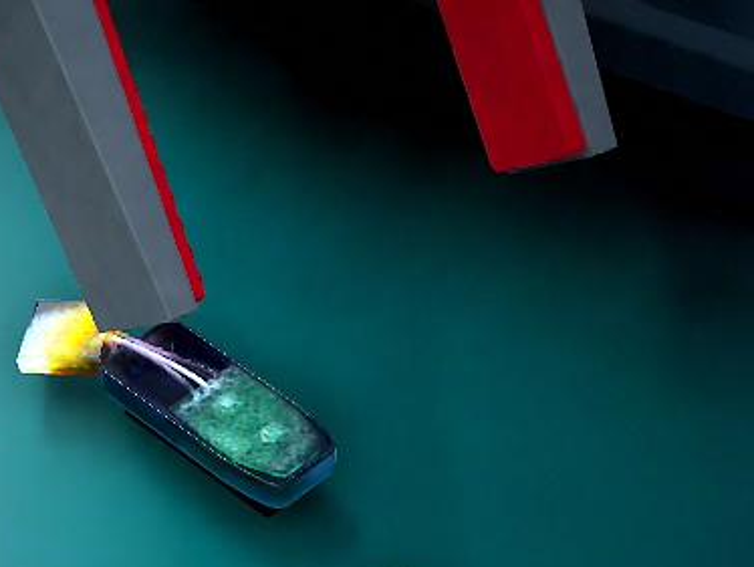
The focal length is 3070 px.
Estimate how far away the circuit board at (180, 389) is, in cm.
56.3
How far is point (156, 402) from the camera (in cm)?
56.4
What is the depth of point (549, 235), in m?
0.607
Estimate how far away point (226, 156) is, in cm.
62.6
